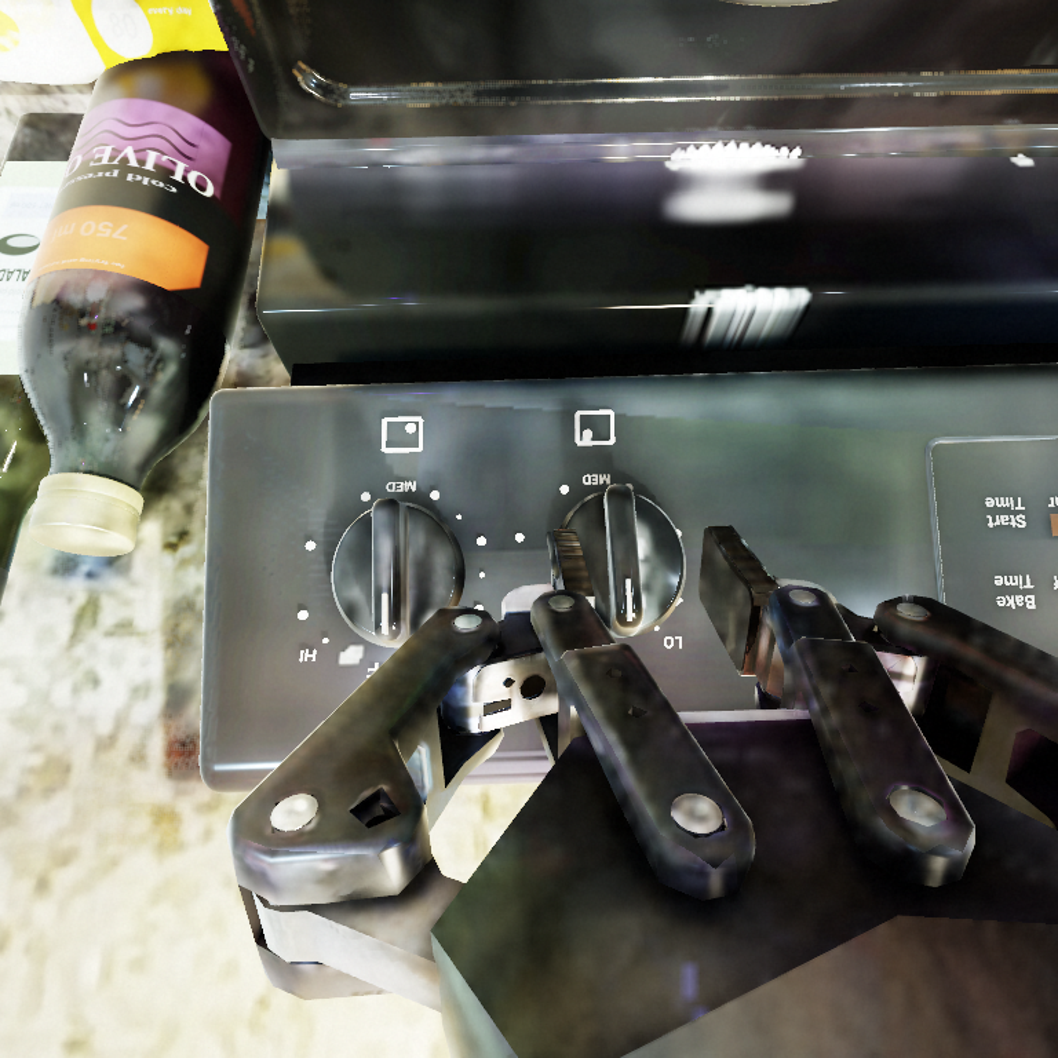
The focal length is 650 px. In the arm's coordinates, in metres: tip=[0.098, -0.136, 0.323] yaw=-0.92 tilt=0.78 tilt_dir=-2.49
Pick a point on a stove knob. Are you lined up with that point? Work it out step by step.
Stove knob: pixel (405, 535)
Where the gripper would land if it went straight down: (582, 9)
Error right in the picture ~ -0.069 m
Error up in the picture ~ -0.036 m
Picture right, in the arm's axes = (cos(yaw), sin(yaw)) = (cos(-0.92), sin(-0.92)) = (0.606, -0.796)
Picture up, in the arm's axes = (-sin(yaw), cos(yaw)) = (0.796, 0.606)
Move = error right * picture right + error up * picture up = -0.069 * (0.606, -0.796) + (-0.036) * (0.796, 0.606) = (-0.070, 0.033) m
Goal = tip + move = (0.098, -0.136) + (-0.070, 0.033) = (0.028, -0.103) m
Length of the move = sqrt((-0.070)**2 + 0.033**2) = 0.077 m
Lined up (within 0.02 m)? 0.077 >= 0.02, so no
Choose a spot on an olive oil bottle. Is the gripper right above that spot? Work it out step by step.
Olive oil bottle: pixel (94, 329)
Where the gripper would land if it went straight down: (582, 9)
Error right in the picture ~ -0.185 m
Error up in the picture ~ -0.029 m
Picture right, in the arm's axes = (cos(yaw), sin(yaw)) = (cos(-0.92), sin(-0.92)) = (0.606, -0.796)
Picture up, in the arm's axes = (-sin(yaw), cos(yaw)) = (0.796, 0.606)
Move = error right * picture right + error up * picture up = -0.185 * (0.606, -0.796) + (-0.029) * (0.796, 0.606) = (-0.135, 0.130) m
Goal = tip + move = (0.098, -0.136) + (-0.135, 0.130) = (-0.037, -0.006) m
Length of the move = sqrt((-0.135)**2 + 0.130**2) = 0.187 m
Lined up (within 0.02 m)? 0.187 >= 0.02, so no
